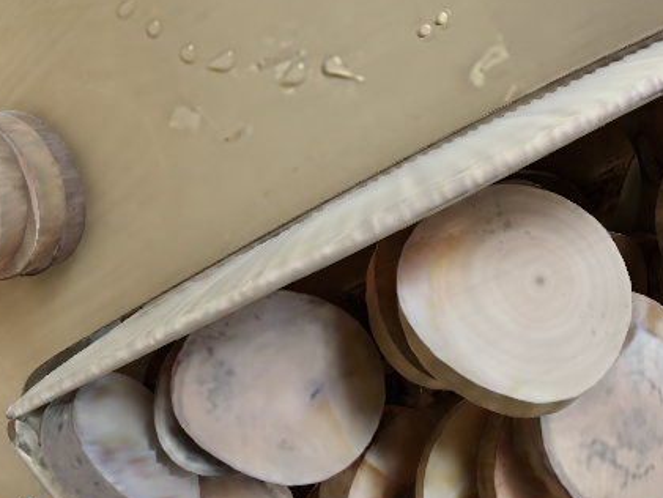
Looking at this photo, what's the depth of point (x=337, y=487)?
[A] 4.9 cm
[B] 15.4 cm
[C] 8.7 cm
B
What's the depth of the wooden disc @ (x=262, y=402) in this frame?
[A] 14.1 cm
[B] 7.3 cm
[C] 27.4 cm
A
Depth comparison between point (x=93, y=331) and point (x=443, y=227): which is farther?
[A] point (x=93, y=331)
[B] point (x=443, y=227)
A
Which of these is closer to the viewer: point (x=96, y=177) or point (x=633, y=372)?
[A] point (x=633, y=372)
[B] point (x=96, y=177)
A
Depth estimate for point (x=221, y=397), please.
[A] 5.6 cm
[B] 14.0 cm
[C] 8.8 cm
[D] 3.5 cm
B
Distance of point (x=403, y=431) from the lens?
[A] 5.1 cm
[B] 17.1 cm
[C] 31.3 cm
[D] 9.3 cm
B
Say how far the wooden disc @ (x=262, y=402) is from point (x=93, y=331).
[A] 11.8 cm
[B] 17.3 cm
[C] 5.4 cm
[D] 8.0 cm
A
